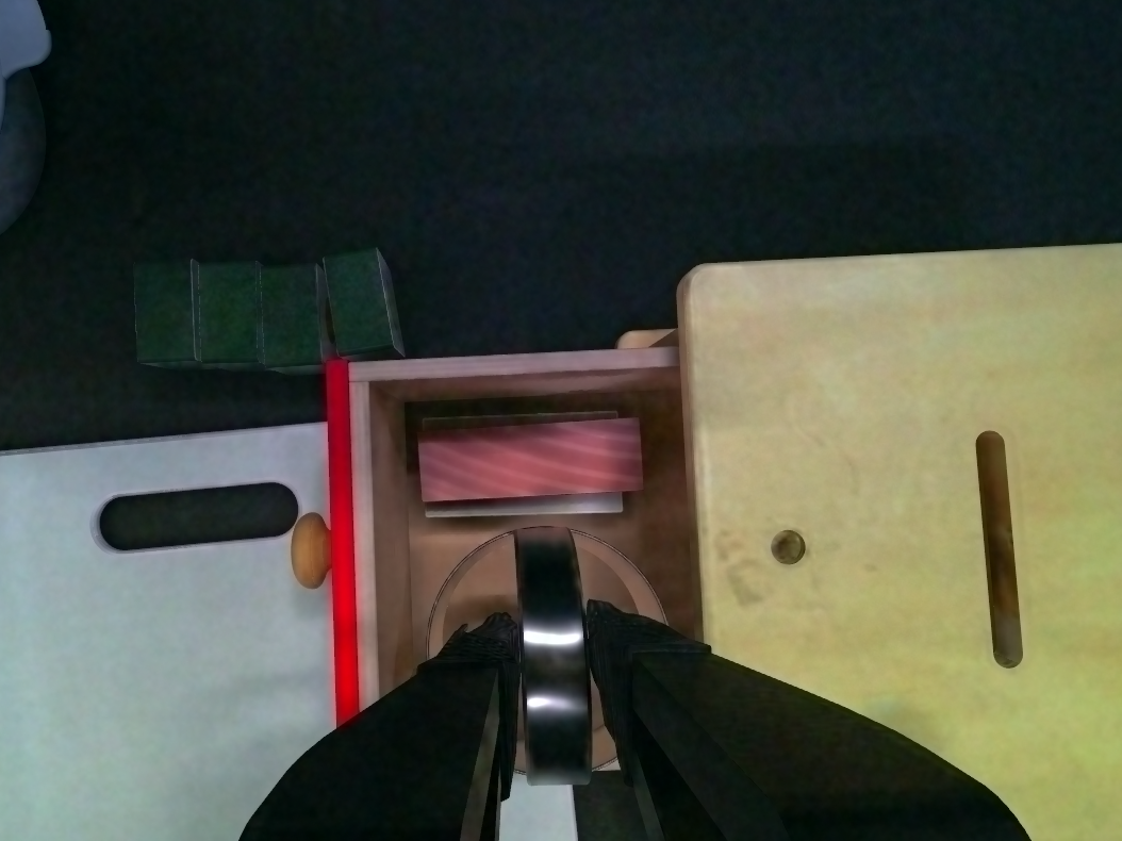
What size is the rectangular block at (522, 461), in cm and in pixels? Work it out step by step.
Real size: about 7.5 cm
Endpoints: (419, 468), (641, 453)
Apparent size = sqrt((641 - 419)^2 + (468 - 453)^2) = 223 px
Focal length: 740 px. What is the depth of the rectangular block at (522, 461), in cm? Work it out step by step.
Depth = focal length * real size / apparent size = 740 * 7.5 / 223 = 24.9 cm
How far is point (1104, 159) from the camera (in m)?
0.299
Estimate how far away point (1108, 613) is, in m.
0.185
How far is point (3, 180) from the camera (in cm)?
26.7
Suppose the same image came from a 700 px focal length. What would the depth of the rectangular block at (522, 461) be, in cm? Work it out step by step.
Depth = focal length * real size / apparent size = 700 * 7.5 / 223 = 23.5 cm
